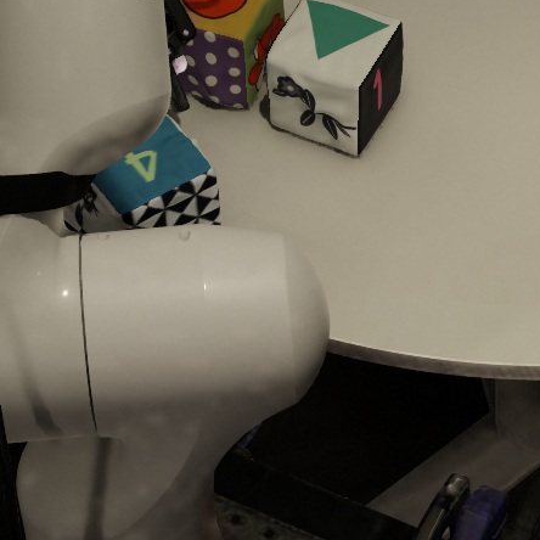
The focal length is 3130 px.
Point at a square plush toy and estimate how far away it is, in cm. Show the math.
Position in the image: (352, 51)
Edge pixels: (309, 138), (357, 6)
Span in the image = √((357 - 309)² + (138 - 6)²) = 140 px
Real span ≈ 10.5 cm
Distance from the camera = focal length × real span / span in the image = 3130 × 10.5 / 140 = 234.8 cm
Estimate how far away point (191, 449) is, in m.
1.679
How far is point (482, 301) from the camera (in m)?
2.237
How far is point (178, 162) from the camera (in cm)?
222.1
